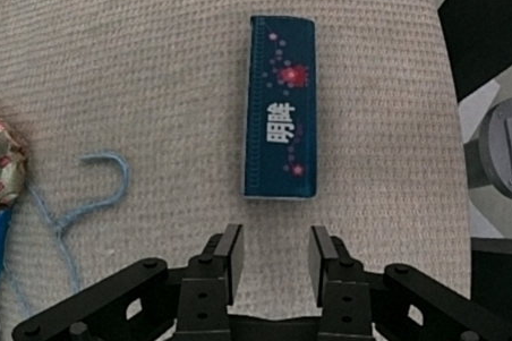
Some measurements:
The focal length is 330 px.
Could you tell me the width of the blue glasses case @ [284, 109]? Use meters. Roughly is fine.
0.06m
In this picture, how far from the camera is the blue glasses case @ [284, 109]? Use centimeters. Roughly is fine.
26cm
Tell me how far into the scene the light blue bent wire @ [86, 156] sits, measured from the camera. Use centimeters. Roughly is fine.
28cm
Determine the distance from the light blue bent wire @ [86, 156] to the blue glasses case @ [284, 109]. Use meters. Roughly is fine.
0.19m
